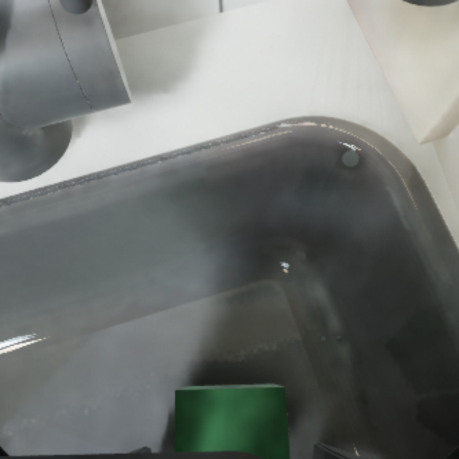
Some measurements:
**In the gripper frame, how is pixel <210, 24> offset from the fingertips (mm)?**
Left 8 millimeters, then up 151 millimeters, then forward 59 millimeters

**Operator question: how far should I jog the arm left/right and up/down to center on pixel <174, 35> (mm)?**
Left 21 millimeters, then up 147 millimeters

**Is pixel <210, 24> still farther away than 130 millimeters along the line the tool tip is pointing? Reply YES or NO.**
NO

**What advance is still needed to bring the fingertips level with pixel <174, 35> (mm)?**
57 millimeters

